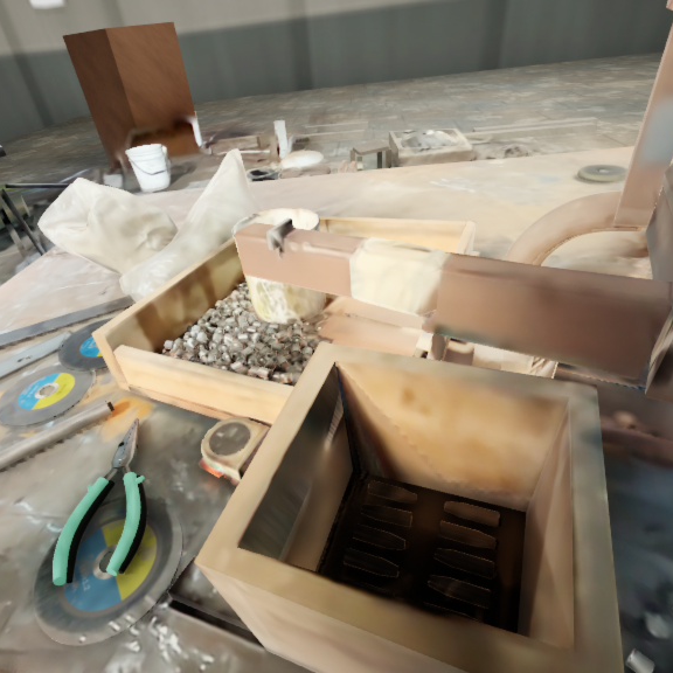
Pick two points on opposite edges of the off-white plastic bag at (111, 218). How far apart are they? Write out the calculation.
True span ≈ 11.4 cm
Edges: (90, 261), (125, 191)
Span in the image = √((125 - 90)² + (261 - 191)²) = 78 px
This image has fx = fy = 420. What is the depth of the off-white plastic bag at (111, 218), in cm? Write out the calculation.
Depth = focal length · true span / span in the image = 420 · 11.4 / 78 = 61.4 cm
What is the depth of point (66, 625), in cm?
26.7
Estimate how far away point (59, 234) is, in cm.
57.7
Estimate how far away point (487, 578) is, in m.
0.254
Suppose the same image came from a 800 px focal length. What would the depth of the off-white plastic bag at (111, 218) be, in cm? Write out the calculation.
Depth = focal length · true span / span in the image = 800 · 11.4 / 78 = 116.9 cm
